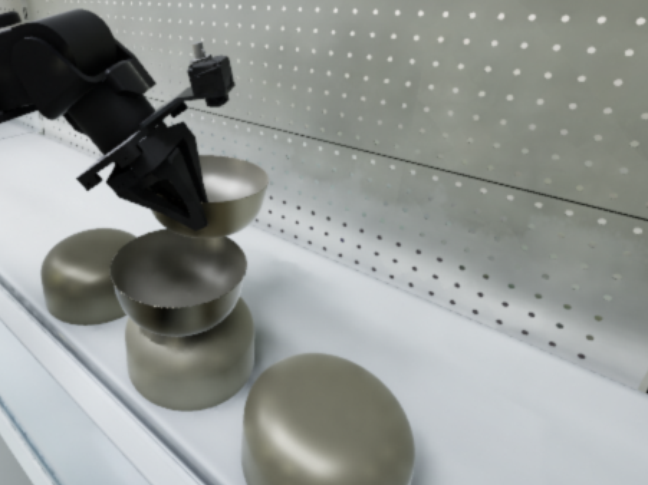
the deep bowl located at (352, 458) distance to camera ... 32.0 cm
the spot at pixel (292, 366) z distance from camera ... 37.1 cm
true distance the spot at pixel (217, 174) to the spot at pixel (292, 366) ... 21.7 cm
